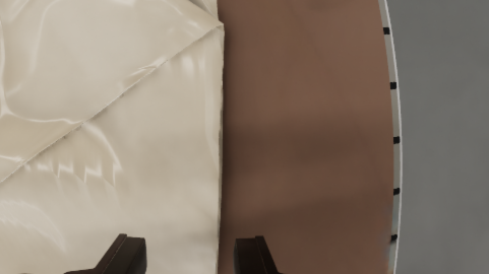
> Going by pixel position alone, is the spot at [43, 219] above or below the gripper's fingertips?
Above.
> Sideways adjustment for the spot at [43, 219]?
Left by 4.3 inches.
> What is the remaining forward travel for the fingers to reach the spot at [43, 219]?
1.3 inches.
